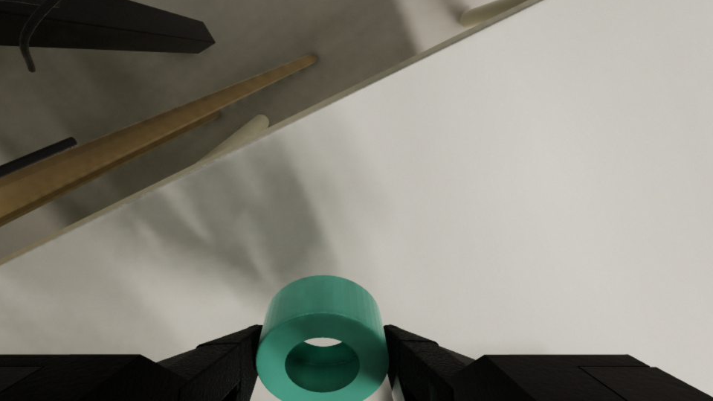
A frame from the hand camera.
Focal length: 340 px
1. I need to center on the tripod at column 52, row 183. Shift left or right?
left
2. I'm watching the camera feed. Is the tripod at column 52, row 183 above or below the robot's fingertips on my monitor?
above
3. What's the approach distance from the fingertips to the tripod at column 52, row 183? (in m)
0.094
